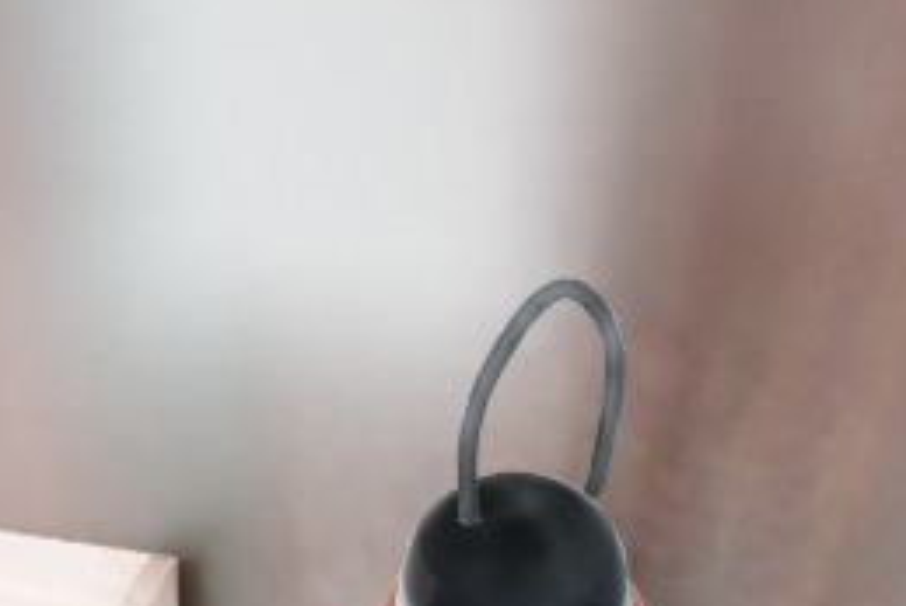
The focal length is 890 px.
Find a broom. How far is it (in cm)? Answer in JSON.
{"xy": [512, 583], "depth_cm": 7.5}
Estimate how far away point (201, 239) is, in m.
0.151
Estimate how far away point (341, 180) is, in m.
0.141
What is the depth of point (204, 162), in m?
0.143
